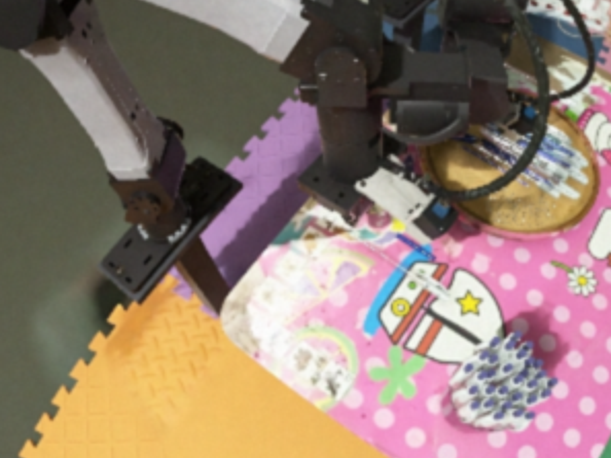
depth order the spot at <29, 311> vs the spot at <301, 259> - farther	The spot at <29, 311>
depth of the round woven bamboo basket located at <523, 233>	58.3cm
nearer of the spot at <223, 202> and the spot at <583, 415>	The spot at <583, 415>
d_depth(the spot at <593, 356>, the spot at <116, 105>)	9.5cm
straight-line distance the spot at <301, 259> to the spot at <116, 105>	29.4cm
the spot at <105, 268> camera range	60.9cm
dist the round woven bamboo basket located at <523, 233> to the spot at <105, 268>	53.4cm
